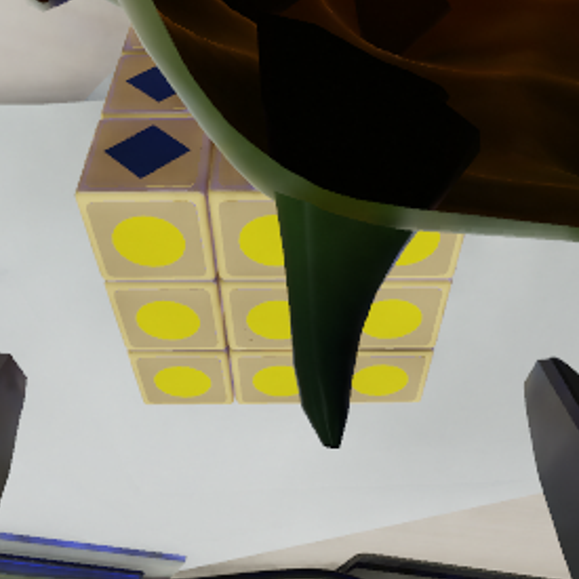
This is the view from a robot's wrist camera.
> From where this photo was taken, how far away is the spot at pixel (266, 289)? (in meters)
0.107
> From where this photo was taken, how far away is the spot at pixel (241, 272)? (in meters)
0.104
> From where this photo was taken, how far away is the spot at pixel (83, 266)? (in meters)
0.188
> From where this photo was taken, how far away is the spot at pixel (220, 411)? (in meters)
0.250
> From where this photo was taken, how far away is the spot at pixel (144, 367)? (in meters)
0.124
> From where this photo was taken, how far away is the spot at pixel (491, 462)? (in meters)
0.282
